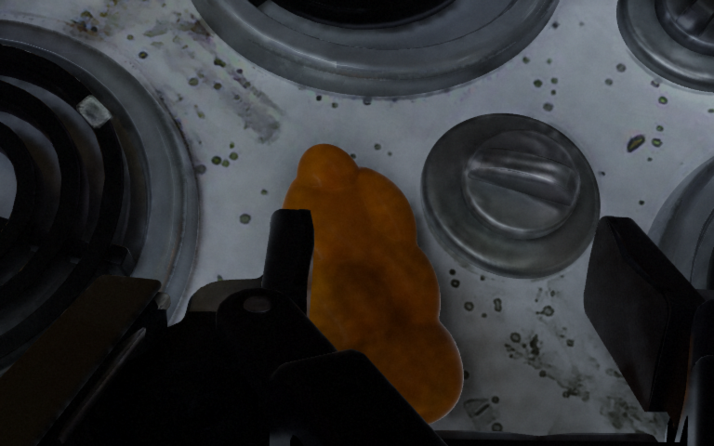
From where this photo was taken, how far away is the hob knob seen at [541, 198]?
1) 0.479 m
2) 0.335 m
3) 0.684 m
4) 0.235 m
4
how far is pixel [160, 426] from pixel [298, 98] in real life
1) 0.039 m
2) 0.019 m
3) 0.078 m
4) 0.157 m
4
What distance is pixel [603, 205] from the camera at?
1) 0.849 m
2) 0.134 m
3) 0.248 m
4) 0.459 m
3
